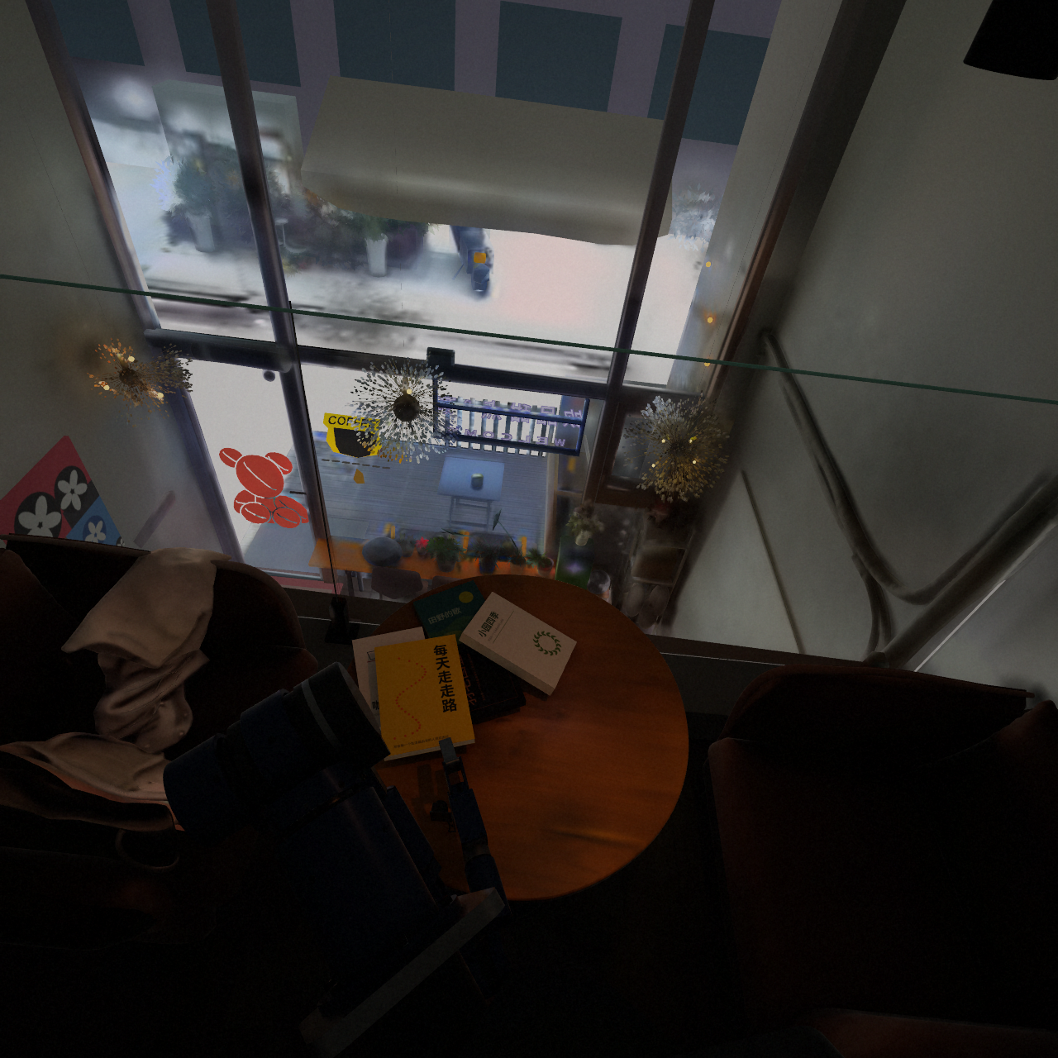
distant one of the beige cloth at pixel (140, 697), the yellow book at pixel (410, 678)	The beige cloth
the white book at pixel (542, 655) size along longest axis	22 centimeters
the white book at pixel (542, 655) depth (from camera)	127 centimeters
